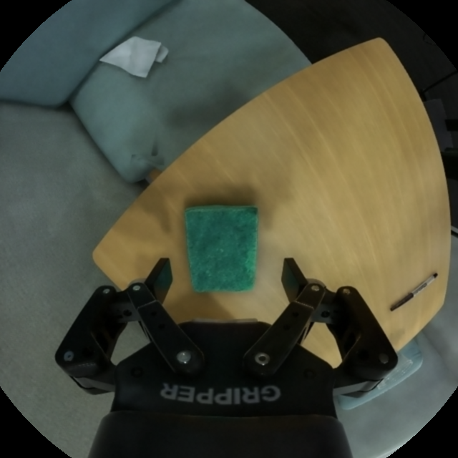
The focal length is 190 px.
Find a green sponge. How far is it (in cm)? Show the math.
Position in the image: (234, 267)
Opposite edges: (186, 248), (256, 248)
Size in the image = 256 - 186 = 70 px
Real size ~ 6.1 cm
Depth = focal length * real size / size in the image = 190 * 6.1 / 70 = 16.6 cm
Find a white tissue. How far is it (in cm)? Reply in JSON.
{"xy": [129, 57], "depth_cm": 30.7}
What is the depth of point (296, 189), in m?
0.17
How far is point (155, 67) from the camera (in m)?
0.35
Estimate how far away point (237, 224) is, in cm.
15.9
